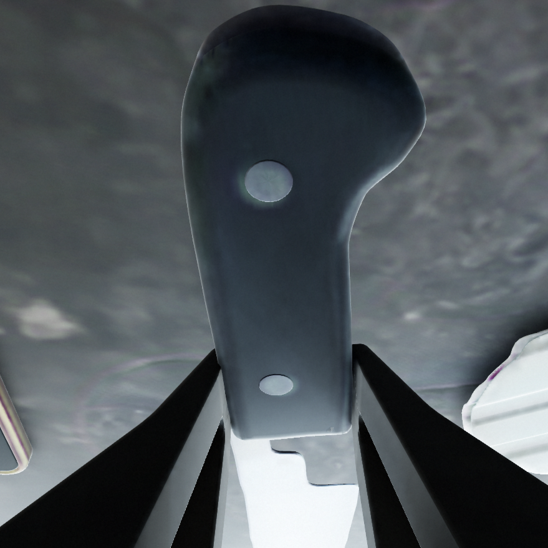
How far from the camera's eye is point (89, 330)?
209 mm

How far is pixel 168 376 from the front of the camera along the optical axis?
22.8cm

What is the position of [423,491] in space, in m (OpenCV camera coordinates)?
(0.017, 0.025, 0.060)

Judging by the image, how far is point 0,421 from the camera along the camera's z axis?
0.758 ft

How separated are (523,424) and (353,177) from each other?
0.204 meters

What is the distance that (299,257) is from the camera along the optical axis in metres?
0.080

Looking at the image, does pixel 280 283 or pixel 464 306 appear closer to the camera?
pixel 280 283

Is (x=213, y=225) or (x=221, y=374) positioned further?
(x=221, y=374)

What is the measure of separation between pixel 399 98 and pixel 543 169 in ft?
0.391

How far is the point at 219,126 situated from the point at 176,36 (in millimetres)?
84

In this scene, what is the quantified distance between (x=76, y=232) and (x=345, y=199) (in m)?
0.129

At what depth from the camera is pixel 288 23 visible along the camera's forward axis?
63 mm

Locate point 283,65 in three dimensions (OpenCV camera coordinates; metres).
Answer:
(0.001, -0.024, 0.061)

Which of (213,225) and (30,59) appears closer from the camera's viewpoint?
(213,225)

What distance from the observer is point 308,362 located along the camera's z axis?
3.82 inches

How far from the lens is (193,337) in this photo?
0.695ft

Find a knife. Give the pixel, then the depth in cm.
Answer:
(256, 161), 6.9 cm

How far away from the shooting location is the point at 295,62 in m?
0.061
